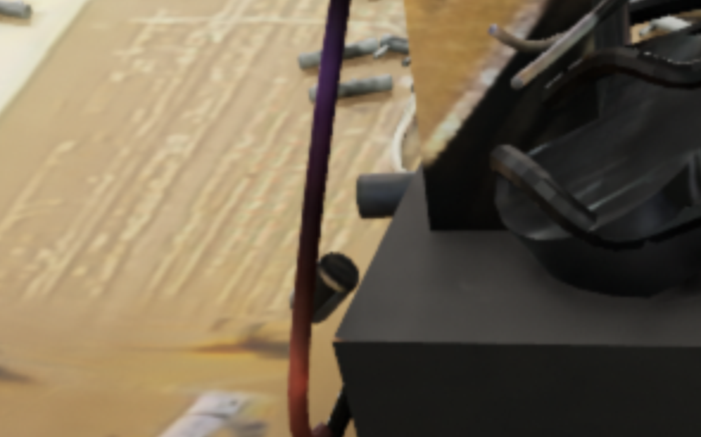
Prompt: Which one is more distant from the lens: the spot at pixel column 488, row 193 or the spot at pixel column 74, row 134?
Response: the spot at pixel column 74, row 134

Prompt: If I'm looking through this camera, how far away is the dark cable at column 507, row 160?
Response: 679 mm

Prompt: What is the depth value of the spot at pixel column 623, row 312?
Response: 669 mm

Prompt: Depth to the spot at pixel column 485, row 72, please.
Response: 690 mm

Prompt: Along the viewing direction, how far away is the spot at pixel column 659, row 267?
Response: 668 mm

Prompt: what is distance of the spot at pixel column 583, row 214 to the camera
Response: 664 mm

